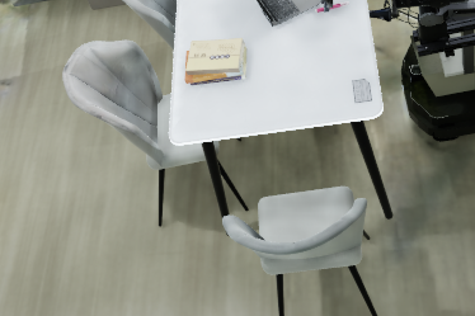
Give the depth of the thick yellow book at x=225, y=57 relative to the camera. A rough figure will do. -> The scene depth at the thick yellow book at x=225, y=57 is 2.8 metres.
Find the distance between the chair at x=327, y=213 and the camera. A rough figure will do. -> The chair at x=327, y=213 has a depth from the camera of 2.7 metres.
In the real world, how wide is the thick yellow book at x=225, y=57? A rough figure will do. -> The thick yellow book at x=225, y=57 has a width of 0.2 metres.
